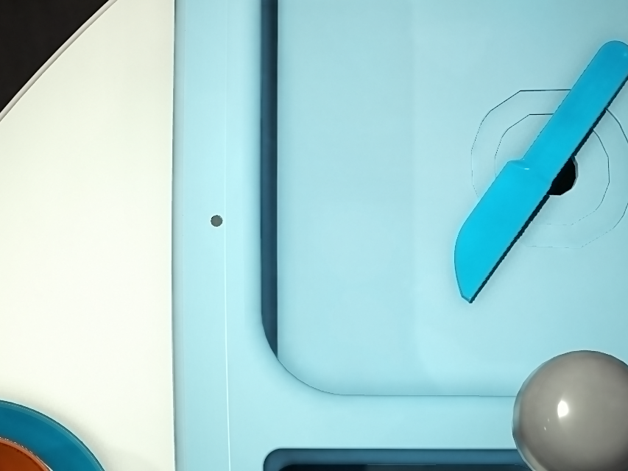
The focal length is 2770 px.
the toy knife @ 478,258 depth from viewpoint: 91.5 centimetres
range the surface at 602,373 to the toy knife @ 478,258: 26.5 centimetres
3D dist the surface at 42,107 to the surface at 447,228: 14.9 centimetres
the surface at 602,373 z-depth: 65.1 centimetres
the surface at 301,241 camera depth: 91.2 centimetres
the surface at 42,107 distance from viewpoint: 95.6 centimetres
